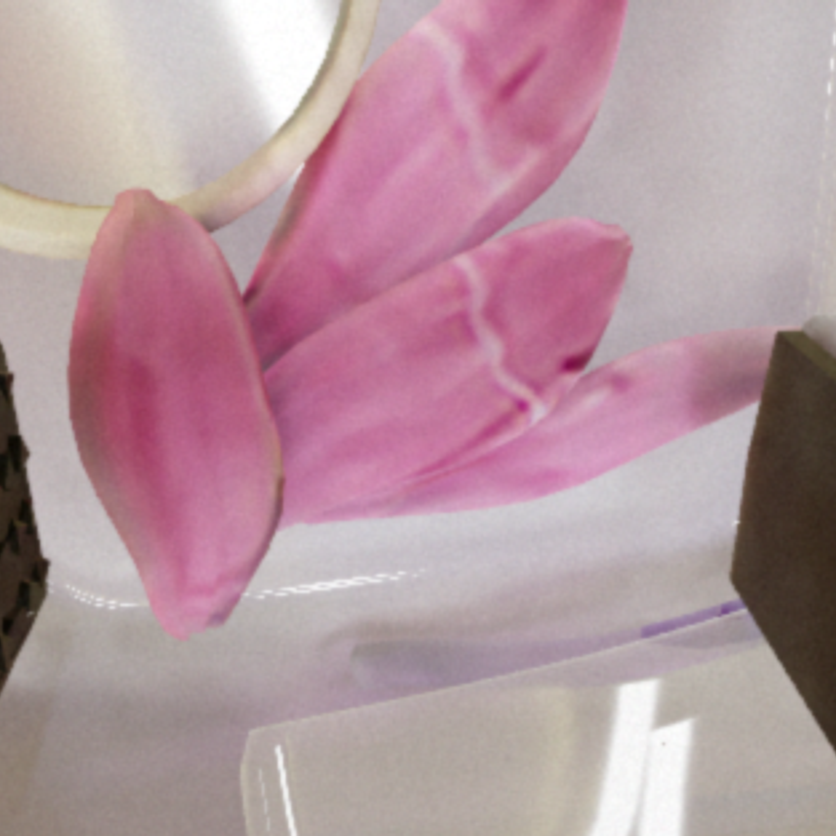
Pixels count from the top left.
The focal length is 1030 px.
Question: To pick up the pink petal located at column 158, row 337, how wide is it across, in millimetres? Just the number.
Answer: 19

Question: So how far away from us is the pink petal located at column 158, row 337 in this picture, in millimetres? Just the number.
Answer: 93

